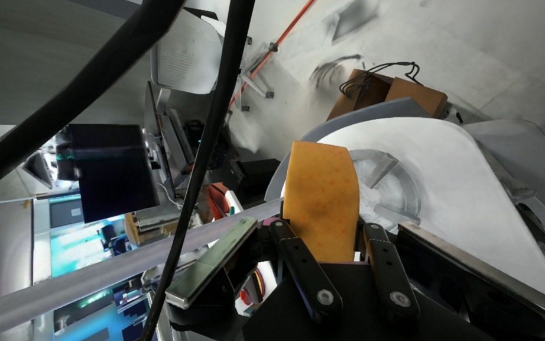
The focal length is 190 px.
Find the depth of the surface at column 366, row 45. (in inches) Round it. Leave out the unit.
40
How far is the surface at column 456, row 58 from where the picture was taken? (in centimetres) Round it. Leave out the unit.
76
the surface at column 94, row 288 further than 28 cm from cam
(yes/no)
No.
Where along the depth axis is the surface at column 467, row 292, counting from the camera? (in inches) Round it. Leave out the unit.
3
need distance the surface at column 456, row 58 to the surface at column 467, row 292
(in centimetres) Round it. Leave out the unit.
112
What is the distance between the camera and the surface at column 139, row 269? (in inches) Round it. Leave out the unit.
8
